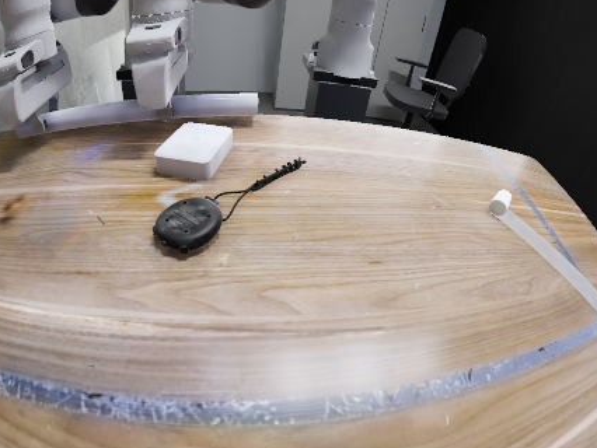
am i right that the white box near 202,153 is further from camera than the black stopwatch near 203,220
Yes
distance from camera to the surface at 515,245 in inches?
14.1
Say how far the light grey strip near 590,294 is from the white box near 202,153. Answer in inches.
23.1
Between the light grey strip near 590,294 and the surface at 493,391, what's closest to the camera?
surface at 493,391
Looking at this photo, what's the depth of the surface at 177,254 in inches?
10.9
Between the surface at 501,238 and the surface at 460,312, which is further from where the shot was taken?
surface at 501,238
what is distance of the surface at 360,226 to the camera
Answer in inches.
13.4
